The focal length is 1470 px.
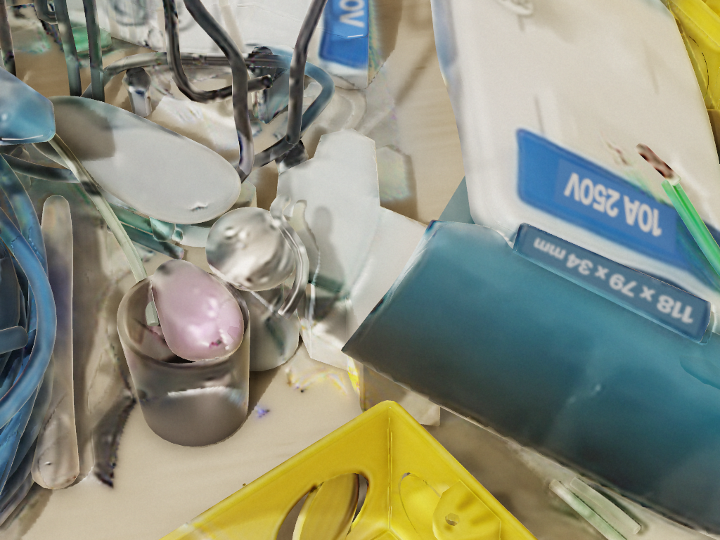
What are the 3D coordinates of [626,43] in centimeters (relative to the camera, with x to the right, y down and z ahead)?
(7.0, -5.9, 38.6)

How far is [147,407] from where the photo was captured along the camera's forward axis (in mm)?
352

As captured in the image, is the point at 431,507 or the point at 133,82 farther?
the point at 133,82

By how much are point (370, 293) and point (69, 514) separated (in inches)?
3.44

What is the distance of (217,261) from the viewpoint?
0.35 metres

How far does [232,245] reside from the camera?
0.35m

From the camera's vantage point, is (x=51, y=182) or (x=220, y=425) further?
(x=51, y=182)

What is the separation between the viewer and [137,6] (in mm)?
466

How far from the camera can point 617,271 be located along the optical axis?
320mm

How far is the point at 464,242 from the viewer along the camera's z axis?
311 millimetres

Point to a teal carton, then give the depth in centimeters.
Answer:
[462,318], 31.8 centimeters

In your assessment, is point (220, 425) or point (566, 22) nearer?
point (220, 425)

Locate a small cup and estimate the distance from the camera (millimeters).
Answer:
(175, 370), 336 millimeters

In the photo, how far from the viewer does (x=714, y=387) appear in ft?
1.09

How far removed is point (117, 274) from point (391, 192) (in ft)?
0.27

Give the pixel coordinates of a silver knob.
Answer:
[268, 240]

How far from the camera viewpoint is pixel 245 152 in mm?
380

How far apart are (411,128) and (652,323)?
135 millimetres

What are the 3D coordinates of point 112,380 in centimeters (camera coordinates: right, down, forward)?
(-6.3, 2.8, 37.2)

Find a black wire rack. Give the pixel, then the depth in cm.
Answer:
(286, 149), 39.7 cm

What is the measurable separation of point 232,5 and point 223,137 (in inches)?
1.75
